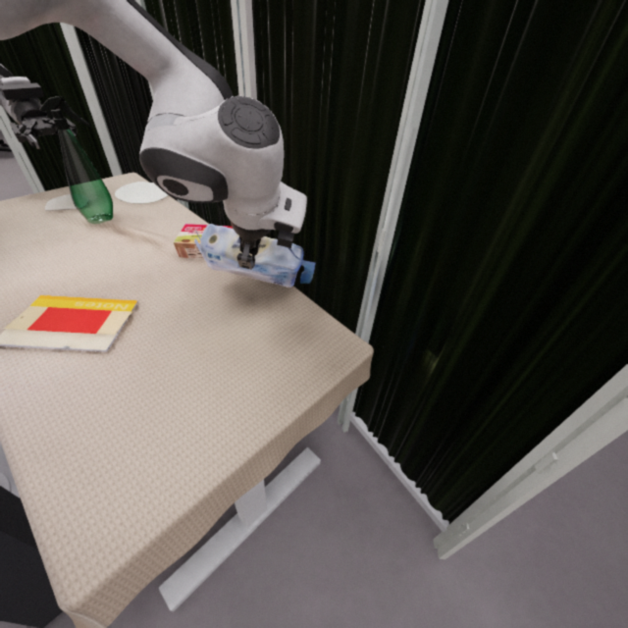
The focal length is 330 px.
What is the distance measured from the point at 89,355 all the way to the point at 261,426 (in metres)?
0.364

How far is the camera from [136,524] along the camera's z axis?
1.413 ft

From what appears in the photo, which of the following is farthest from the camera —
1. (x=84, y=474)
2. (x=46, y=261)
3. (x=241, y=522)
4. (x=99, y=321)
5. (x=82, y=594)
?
(x=241, y=522)

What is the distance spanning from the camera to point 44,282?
0.774 meters

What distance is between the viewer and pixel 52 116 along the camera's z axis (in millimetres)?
814

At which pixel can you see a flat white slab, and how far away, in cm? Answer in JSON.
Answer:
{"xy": [141, 189], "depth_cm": 116.0}

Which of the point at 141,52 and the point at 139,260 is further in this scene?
the point at 139,260

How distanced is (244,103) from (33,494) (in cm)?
57.6

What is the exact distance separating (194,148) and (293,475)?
42.33 inches

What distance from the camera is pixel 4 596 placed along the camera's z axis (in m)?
0.703

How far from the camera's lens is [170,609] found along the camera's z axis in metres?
0.880

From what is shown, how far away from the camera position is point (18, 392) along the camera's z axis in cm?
56.1

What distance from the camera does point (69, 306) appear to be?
2.321 feet

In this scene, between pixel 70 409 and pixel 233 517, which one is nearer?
pixel 70 409

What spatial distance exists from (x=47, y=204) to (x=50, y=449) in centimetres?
89.3

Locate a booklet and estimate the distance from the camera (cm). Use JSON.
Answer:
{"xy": [105, 343], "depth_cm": 63.7}

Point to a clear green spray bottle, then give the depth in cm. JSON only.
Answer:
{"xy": [88, 179], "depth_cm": 89.8}

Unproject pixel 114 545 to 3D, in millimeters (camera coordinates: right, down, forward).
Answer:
(-249, 289, 413)

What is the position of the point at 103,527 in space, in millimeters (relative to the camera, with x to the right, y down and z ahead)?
(-271, 275, 426)

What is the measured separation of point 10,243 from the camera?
0.880 m
